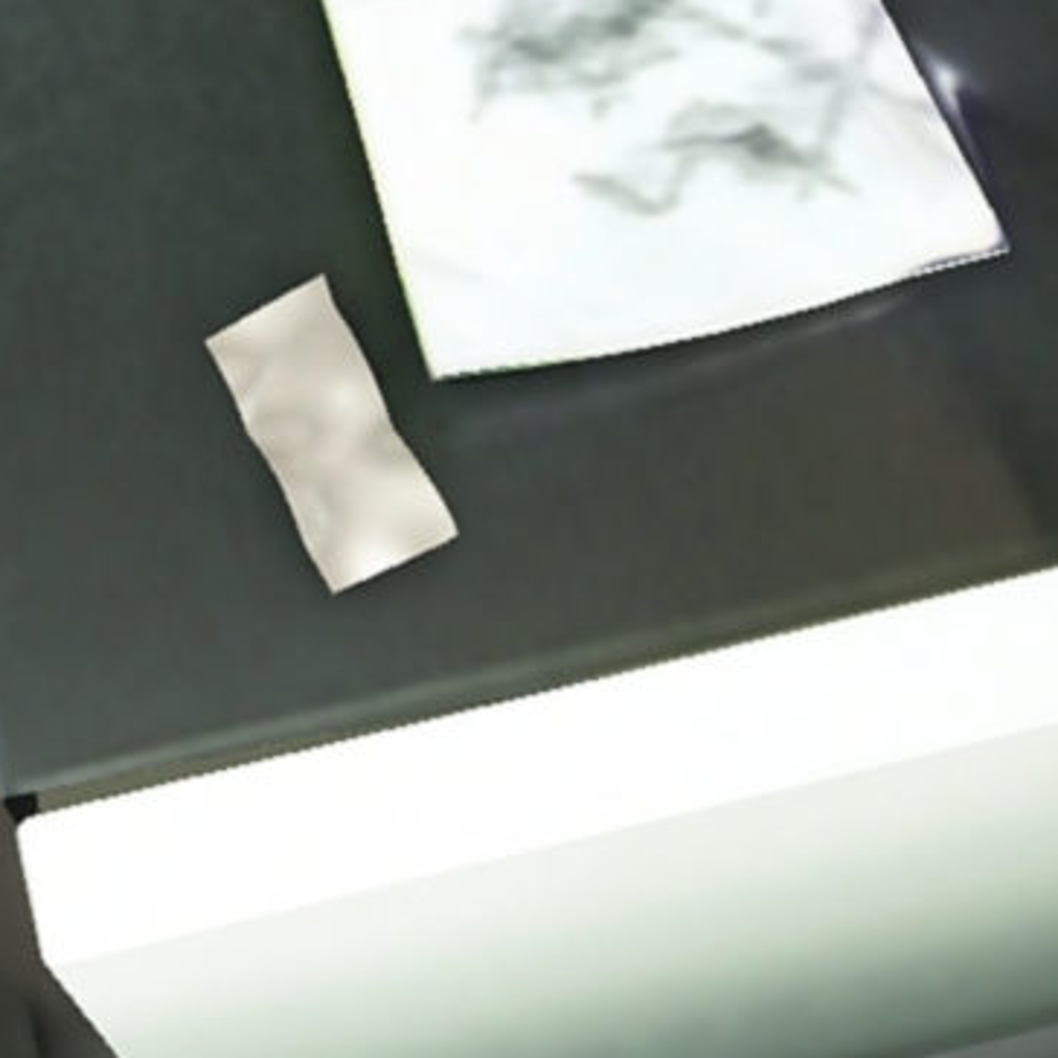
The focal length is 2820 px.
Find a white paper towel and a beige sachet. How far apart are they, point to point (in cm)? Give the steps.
White paper towel: at (699, 164), depth ≈ 55.7 cm
Beige sachet: at (312, 353), depth ≈ 54.7 cm
Difference across the image ≈ 8.5 cm
Depth difference = 55.7 - 54.7 = 1.0 cm
Straight-line distance = √(difference across the image² + depth difference²) = √(8.5² + 1.0²) = 8.6 cm
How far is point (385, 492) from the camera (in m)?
0.541
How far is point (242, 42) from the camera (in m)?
0.574
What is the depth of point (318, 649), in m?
0.536
